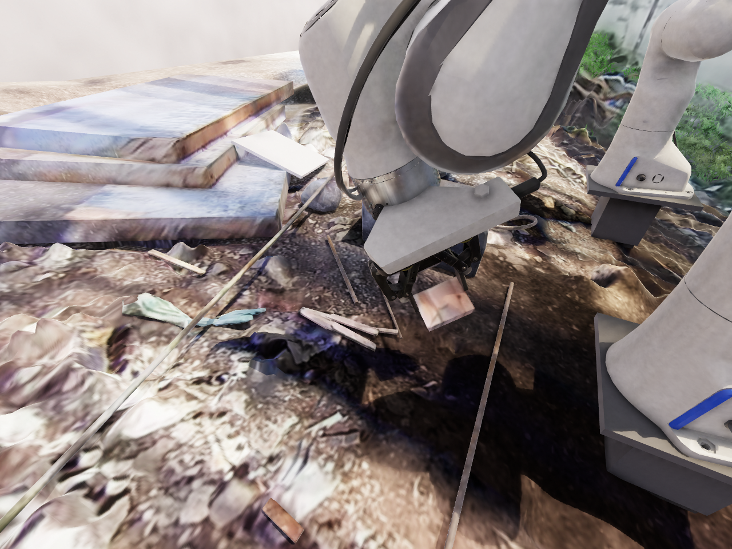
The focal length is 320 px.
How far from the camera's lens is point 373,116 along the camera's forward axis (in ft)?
0.878

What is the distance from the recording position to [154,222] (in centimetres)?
73.2

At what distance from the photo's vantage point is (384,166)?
296 millimetres

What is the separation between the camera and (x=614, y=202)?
867mm

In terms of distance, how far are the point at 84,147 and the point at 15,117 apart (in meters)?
0.285

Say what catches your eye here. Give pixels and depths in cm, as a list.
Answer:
- small wood offcut (445, 310): 44.6 cm
- long thin rod (118, 402): 41.6 cm
- pale wood strip (333, 326): 58.8 cm
- flat rectangular slab (210, 162): 85.8 cm
- white board (282, 153): 105.7 cm

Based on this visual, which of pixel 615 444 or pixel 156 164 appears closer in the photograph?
pixel 615 444

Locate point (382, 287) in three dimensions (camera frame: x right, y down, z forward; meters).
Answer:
(0.022, 0.017, 0.414)

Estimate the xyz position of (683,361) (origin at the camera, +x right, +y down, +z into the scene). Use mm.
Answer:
(322, 89, 328)

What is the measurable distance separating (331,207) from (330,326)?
41.4 cm

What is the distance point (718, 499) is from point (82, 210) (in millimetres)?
1213

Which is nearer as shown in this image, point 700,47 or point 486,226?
point 486,226

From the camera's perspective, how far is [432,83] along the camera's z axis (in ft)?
0.581

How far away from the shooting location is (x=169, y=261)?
2.384ft

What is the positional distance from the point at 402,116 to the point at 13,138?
3.928ft

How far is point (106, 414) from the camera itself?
0.405 meters

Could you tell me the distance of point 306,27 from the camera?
245mm
